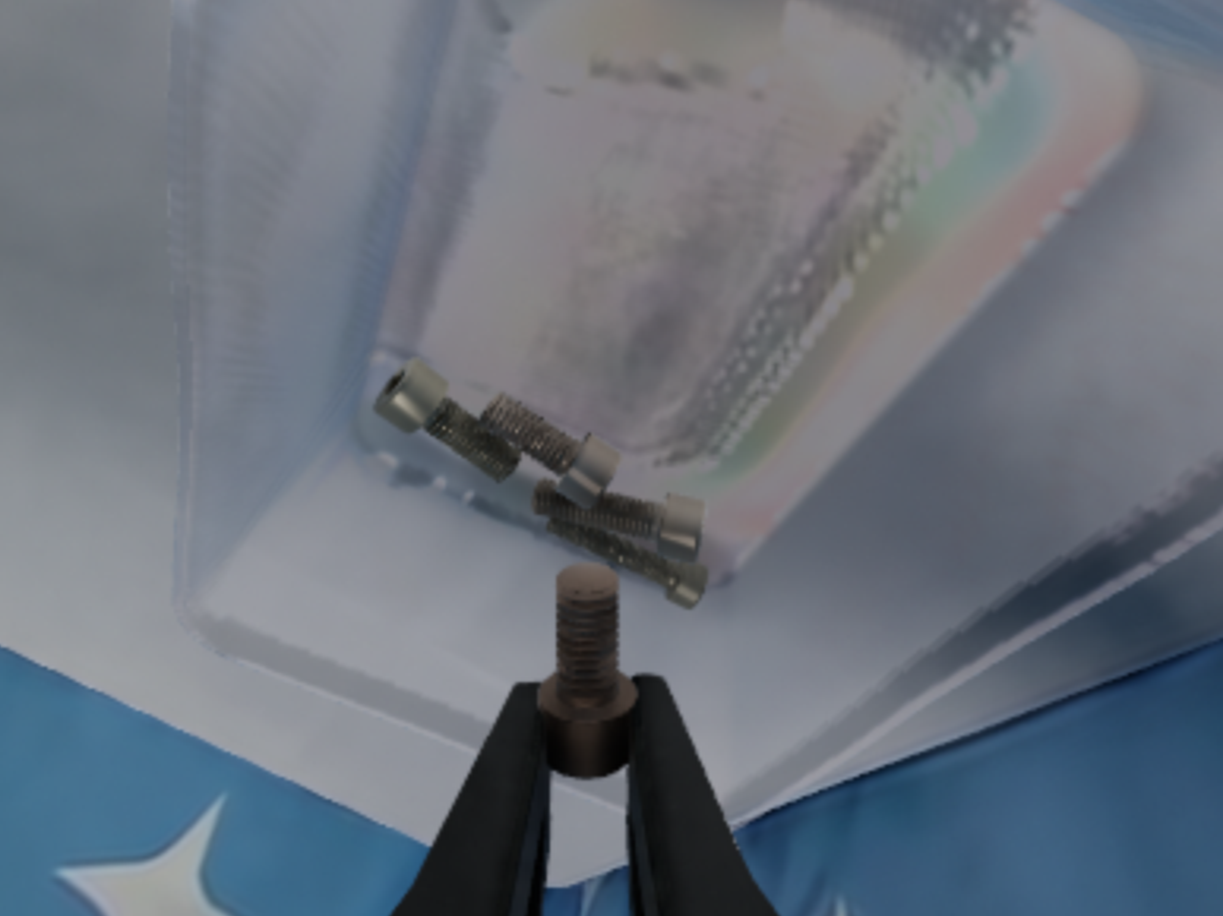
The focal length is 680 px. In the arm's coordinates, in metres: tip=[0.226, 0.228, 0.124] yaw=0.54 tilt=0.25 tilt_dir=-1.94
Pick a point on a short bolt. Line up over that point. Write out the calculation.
Short bolt: at (586, 478)
Spot straight below the gripper: (640, 460)
Error right in the picture ≈ -0.009 m
Error up in the picture ≈ 0.005 m (measured in the arm's xy plane; from this camera angle, the point appears below the landing spot)
Picture right, in the arm's axes = (cos(yaw), sin(yaw)) = (cos(0.54), sin(0.54)) = (0.858, 0.514)
Picture up, in the arm's axes = (-sin(yaw), cos(yaw)) = (-0.514, 0.858)
Move = error right × picture right + error up × picture up = -0.009 × (0.858, 0.514) + 0.005 × (-0.514, 0.858) = (-0.010, 0.000) m
Goal = tip + move = (0.226, 0.228) + (-0.010, 0.000) = (0.216, 0.228) m
Length of the move = √((-0.010)² + 0.000²) = 0.010 m
Lined up before the move (within 0.02 m)? 0.010 < 0.02, so yes
